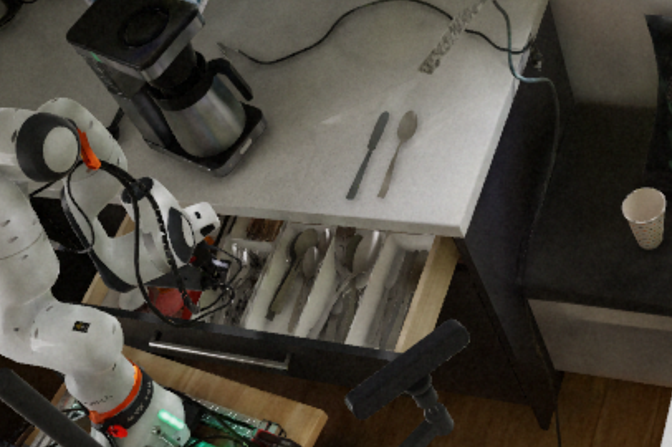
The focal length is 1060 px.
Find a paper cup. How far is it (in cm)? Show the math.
Pixel: (648, 209)
Edge pixels: (643, 187), (643, 248)
Size in the image = 248 - 187 = 61 px
True size ≈ 12.9 cm
Depth = focal length * true size / size in the image = 1060 * 12.9 / 61 = 224.2 cm
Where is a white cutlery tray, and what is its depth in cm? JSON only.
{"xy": [308, 320], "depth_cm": 210.9}
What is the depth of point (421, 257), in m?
2.120
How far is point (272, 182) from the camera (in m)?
2.155
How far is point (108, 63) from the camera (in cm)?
203.0
